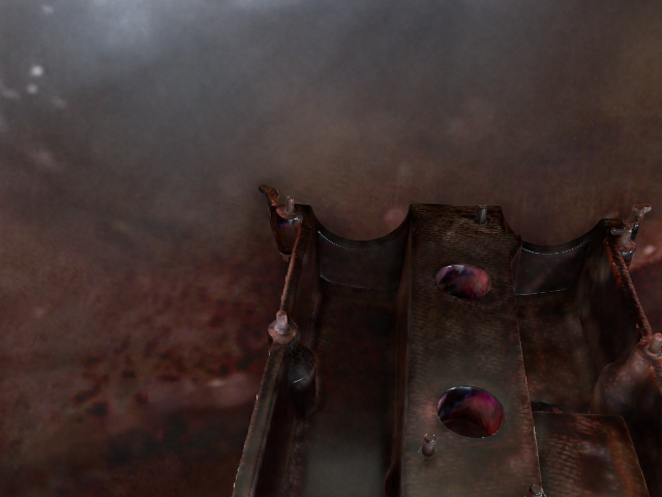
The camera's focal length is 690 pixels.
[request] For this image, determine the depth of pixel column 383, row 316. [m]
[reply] ~0.433 metres
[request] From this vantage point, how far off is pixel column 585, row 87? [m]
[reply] ~0.442 metres
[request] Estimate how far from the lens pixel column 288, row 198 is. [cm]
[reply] ~41.3 centimetres
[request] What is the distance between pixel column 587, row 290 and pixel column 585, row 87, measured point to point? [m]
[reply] ~0.133 metres
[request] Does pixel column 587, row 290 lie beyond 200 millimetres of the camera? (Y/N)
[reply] Y
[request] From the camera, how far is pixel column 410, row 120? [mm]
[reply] ~472 millimetres
